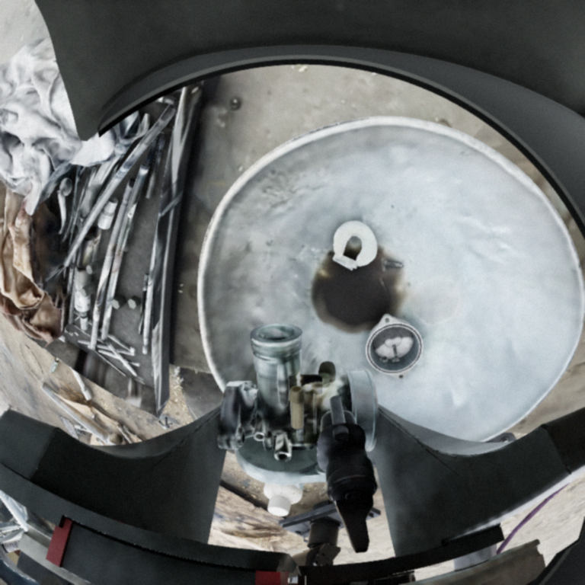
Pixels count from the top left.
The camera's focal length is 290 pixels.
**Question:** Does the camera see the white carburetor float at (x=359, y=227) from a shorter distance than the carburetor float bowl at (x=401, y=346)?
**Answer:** yes

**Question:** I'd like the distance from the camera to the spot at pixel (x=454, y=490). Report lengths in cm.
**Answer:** 5 centimeters

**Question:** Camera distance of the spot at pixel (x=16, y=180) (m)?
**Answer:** 0.21 meters

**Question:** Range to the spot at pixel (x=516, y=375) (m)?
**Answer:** 0.20 meters

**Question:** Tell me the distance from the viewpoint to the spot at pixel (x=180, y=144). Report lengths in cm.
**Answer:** 22 centimeters

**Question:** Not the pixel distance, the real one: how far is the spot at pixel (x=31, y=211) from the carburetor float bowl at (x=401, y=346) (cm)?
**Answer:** 43 centimeters

